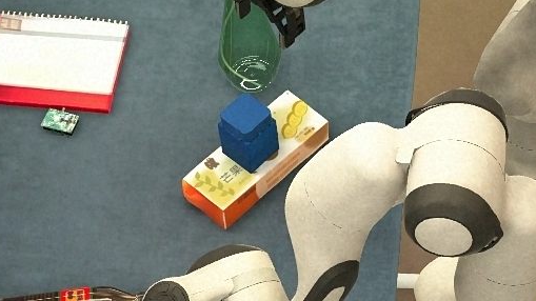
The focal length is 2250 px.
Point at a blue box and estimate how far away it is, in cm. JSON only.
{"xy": [236, 128], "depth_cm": 336.8}
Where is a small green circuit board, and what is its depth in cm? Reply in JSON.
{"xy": [70, 123], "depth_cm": 356.2}
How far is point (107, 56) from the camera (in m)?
3.64
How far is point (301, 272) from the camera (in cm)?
273.4
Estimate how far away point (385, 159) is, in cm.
262.1
